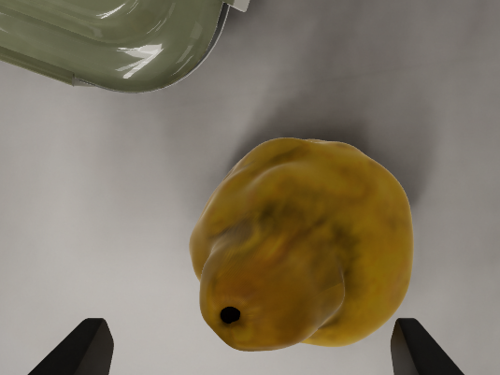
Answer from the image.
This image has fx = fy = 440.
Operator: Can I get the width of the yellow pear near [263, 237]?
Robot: 6.7 centimetres.
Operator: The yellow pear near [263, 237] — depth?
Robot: 10.3 centimetres.
